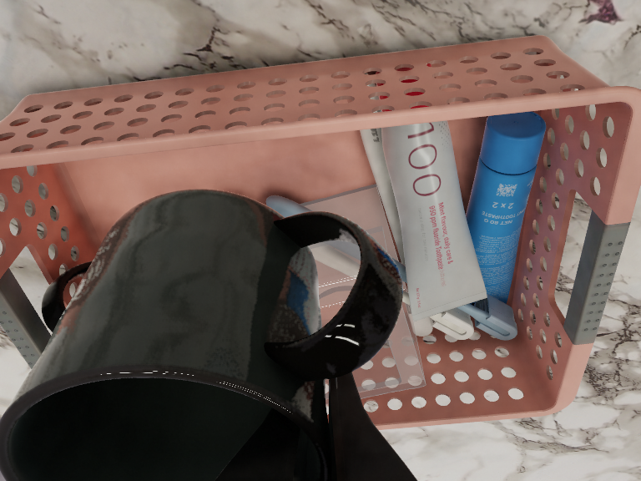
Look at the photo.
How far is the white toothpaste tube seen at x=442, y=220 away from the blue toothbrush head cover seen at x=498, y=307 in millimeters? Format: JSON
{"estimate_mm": 103}
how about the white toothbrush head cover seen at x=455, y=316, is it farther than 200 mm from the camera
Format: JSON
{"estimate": true}
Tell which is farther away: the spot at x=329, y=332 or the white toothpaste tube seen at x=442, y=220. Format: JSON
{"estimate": "white toothpaste tube seen at x=442, y=220"}
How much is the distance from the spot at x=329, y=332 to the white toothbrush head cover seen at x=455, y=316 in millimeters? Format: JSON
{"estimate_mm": 242}
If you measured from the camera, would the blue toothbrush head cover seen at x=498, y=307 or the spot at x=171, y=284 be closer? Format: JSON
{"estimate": "spot at x=171, y=284"}
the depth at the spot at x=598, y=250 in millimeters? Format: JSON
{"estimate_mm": 252}
